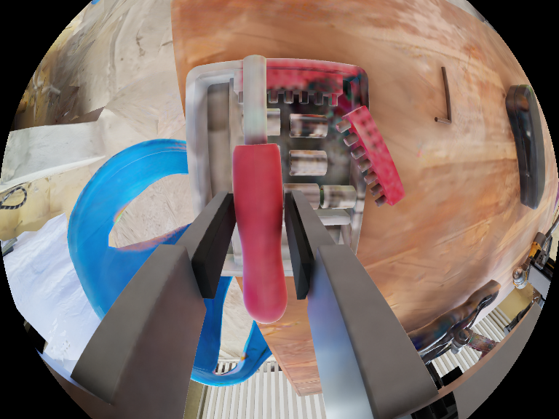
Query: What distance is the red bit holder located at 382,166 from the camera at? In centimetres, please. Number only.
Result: 10.3
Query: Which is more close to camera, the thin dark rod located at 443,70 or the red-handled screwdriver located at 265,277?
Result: red-handled screwdriver
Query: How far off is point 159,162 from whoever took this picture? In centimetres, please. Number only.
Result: 20.8
